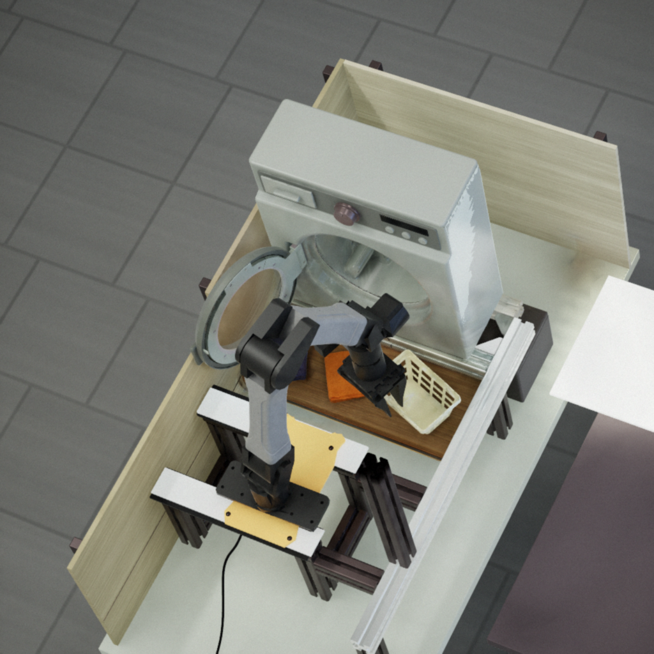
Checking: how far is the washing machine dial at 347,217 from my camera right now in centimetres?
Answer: About 423 cm.
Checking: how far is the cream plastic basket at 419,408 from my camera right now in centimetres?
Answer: About 451 cm.
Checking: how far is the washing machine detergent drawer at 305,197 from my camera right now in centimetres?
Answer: About 427 cm.
